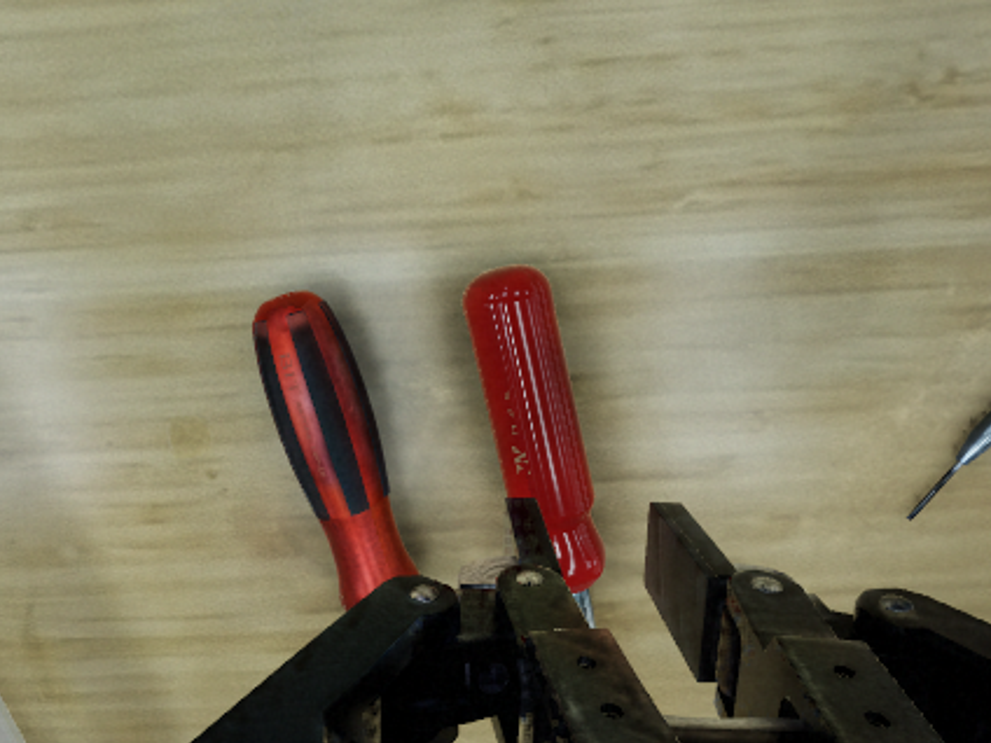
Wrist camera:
Moving straight along its axis, the tool tip reaches the level of the thin steel screwdriver at (989,431) after 69 millimetres.
From the fingertips, the distance to pixel (248,169) comes to 154 millimetres.
The depth of the red screwdriver handle at (290,360) is 206 millimetres.
For the fingers to line up with the red screwdriver handle at (290,360), the hand should shift 79 millimetres left.
Horizontally, the thin steel screwdriver at (989,431) is offset from the gripper to the right.
The approach-axis offset between the TCP and pixel (281,185) is 78 millimetres.
